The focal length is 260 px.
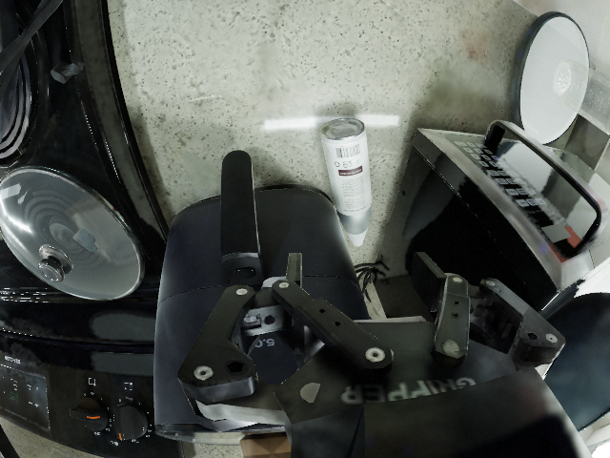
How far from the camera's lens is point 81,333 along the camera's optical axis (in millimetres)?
322

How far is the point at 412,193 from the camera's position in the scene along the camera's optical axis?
1.111 ft

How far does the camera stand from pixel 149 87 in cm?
23.2

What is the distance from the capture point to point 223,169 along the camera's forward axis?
26.5 centimetres

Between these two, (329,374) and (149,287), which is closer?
(329,374)

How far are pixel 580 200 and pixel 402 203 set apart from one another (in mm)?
269

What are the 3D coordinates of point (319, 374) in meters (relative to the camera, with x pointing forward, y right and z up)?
(0.072, 0.005, -0.044)

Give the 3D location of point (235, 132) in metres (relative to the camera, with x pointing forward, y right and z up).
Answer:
(0.297, -0.083, 0.117)

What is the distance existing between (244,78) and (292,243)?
0.625ft

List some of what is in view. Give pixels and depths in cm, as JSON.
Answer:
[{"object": "can", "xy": [339, 137], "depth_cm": 27.3}, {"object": "fryer basket", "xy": [298, 220], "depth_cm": 31.0}, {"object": "glass pan lid", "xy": [44, 230], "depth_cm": 21.6}, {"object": "large clear bottle", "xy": [574, 96], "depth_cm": 22.4}]

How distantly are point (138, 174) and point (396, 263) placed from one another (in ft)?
1.299

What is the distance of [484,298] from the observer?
0.107 metres

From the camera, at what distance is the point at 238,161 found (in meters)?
0.268

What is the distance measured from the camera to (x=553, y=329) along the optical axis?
2.68 inches

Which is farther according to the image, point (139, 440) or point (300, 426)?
point (139, 440)

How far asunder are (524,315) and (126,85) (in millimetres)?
383

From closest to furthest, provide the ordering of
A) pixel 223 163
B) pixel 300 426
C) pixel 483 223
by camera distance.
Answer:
1. pixel 300 426
2. pixel 483 223
3. pixel 223 163

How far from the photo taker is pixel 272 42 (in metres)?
0.230
